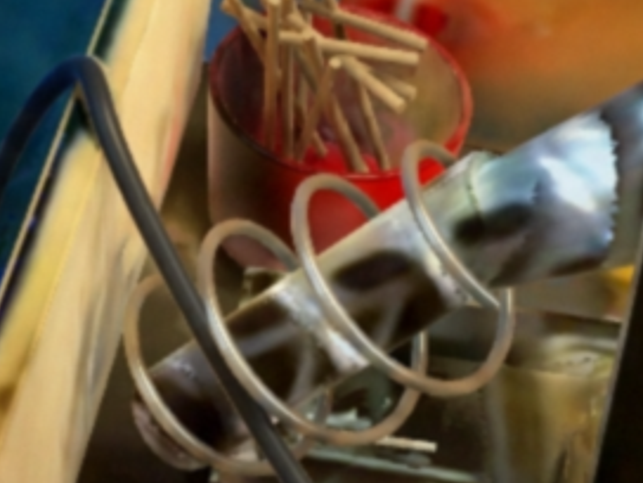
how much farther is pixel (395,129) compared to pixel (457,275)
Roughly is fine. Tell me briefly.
5 in, approximately.
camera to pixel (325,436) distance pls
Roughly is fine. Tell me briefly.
Maybe 14 in.
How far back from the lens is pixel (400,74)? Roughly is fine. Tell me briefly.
About 18 in from the camera.
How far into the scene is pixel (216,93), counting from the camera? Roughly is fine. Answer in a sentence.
Its depth is about 17 in.
